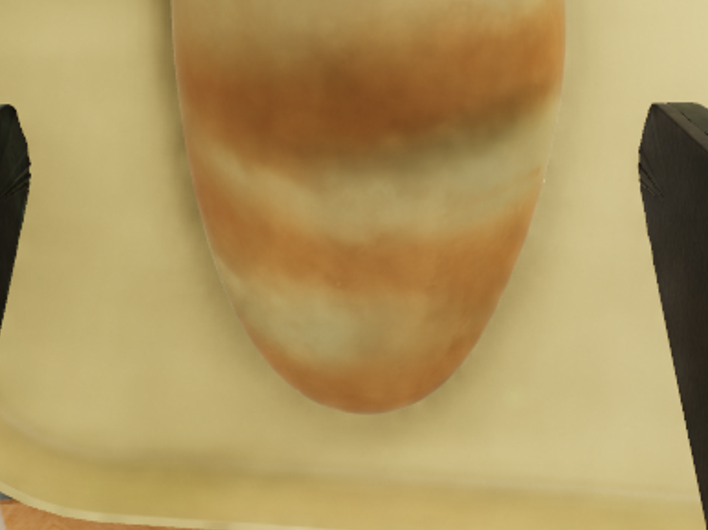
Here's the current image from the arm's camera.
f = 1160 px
Question: depth from camera for point <134, 145>
(in millimeters) Leave out the unit.
Answer: 205

Question: If you stretched a string from point <632, 161> straight to the long striped bread @ <408, 52>, how long would it be (millimeters)? Leave out the unit.
Answer: 60

Question: Which sits in front relative to the camera, point <558, 457> or the long striped bread @ <408, 52>?
Answer: long striped bread @ <408, 52>

Question: Let me know whether point <11, 8> is farther from the camera than 500 millimeters. Reply YES or NO.
Answer: NO

Question: point <202, 181> further than 400 millimeters from cam
Reply YES or NO.
Answer: NO

Question: Point <363, 163> nearer to the lens than point <632, 161>? Reply YES or NO.
Answer: YES

Question: Looking at this photo, what's the depth of point <229, 137> (millimeters)? Leave out the unit.
Answer: 175

Question: Measure the straight-line distance from point <229, 137> to point <11, 8>. (in millimeters) Leave out the unit.
Answer: 49

